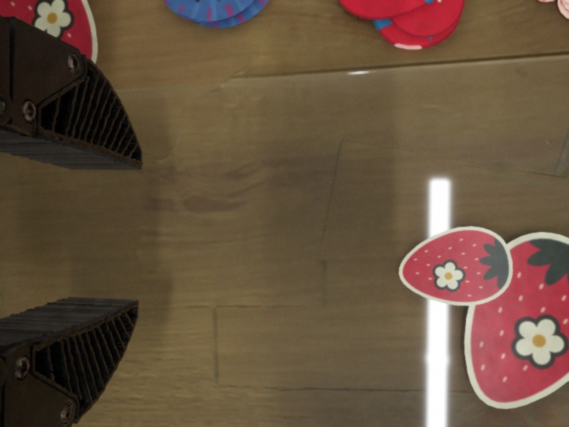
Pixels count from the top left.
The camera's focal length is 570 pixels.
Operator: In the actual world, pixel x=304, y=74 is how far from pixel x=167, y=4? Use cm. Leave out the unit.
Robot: 6.8
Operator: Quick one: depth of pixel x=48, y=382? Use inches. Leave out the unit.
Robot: 5.4
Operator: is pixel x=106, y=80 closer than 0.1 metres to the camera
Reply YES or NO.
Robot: NO
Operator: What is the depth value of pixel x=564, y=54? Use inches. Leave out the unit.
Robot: 8.9
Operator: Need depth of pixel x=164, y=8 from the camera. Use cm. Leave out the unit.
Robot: 25.3
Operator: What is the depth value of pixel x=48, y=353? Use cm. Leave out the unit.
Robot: 13.8
